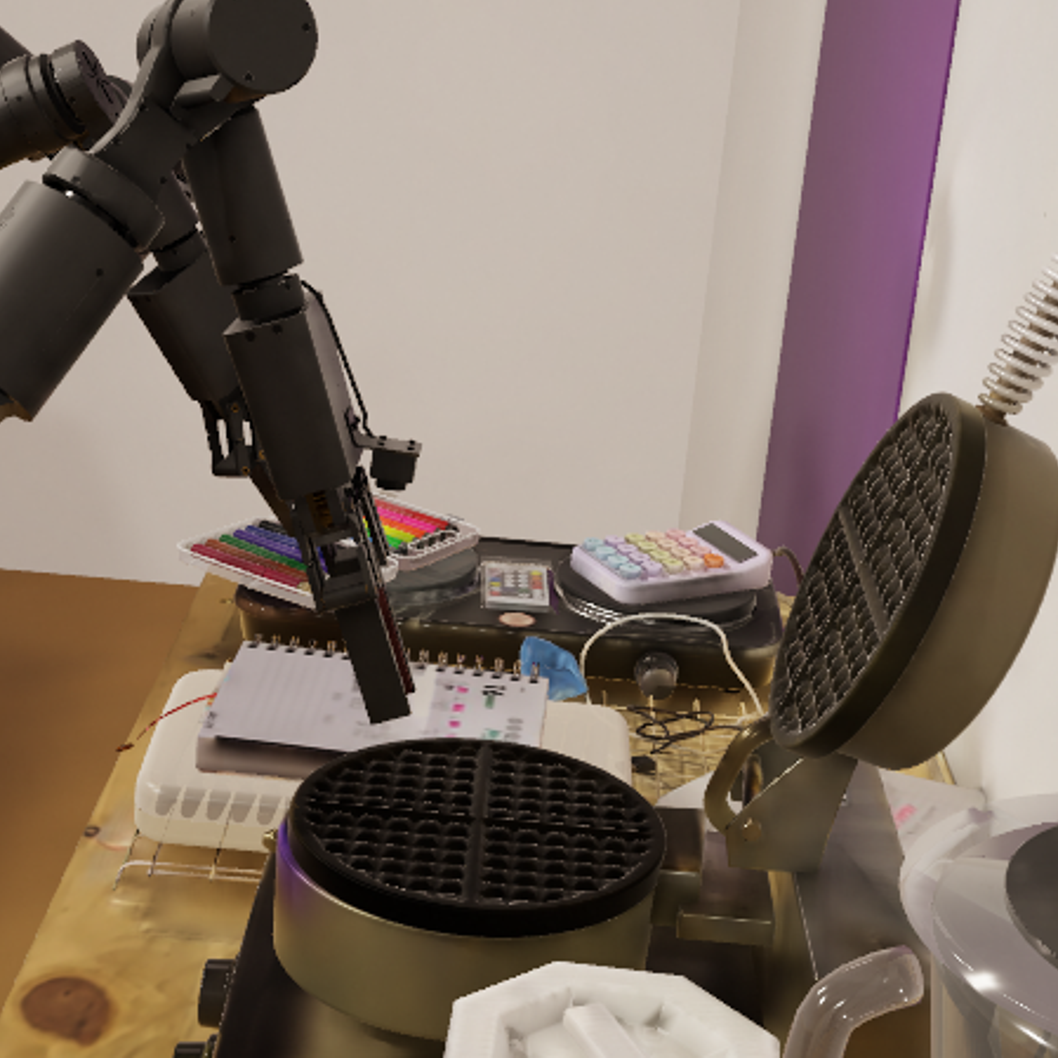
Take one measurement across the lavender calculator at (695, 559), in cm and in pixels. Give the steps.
Real size ≈ 15.6 cm
Edge pixels: (582, 575), (770, 550)
Size in pixels = sqrt((770 - 582)^2 + (575 - 550)^2) = 190 px
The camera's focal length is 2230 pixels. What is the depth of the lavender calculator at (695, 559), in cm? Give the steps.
Distance = focal length * real size / size in pixels = 2230 * 15.6 / 190 = 183.1 cm
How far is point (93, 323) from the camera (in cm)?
108.1
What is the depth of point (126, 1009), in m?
1.240
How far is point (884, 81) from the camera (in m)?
2.232
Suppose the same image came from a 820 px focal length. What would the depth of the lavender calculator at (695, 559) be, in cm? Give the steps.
Distance = focal length * real size / size in pixels = 820 * 15.6 / 190 = 67.3 cm
